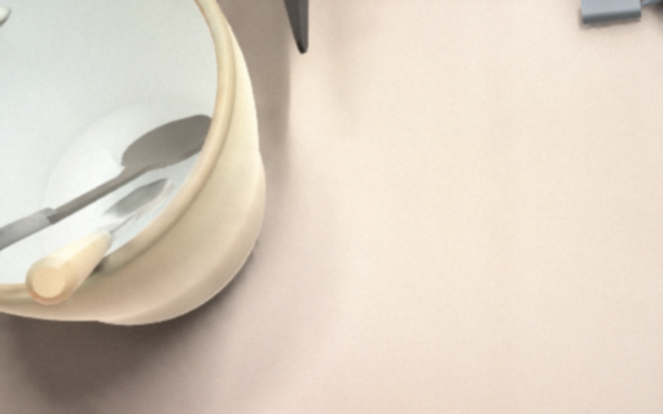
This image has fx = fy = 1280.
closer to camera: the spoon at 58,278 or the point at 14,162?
Between the spoon at 58,278 and the point at 14,162, the one that comes first in depth is the spoon at 58,278.

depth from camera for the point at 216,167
The camera is separated from the point at 216,167 by 27.6 cm.

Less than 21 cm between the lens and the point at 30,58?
No.

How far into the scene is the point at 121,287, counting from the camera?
Measured from the camera, the point at 121,287 is 27.9 cm away.

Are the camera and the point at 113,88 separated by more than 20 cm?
Yes.

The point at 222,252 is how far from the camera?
The image puts the point at 222,252 at a depth of 31.0 cm.

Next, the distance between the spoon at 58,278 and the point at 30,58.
Going straight from the spoon at 58,278 to the point at 30,58 covers 13.4 cm.

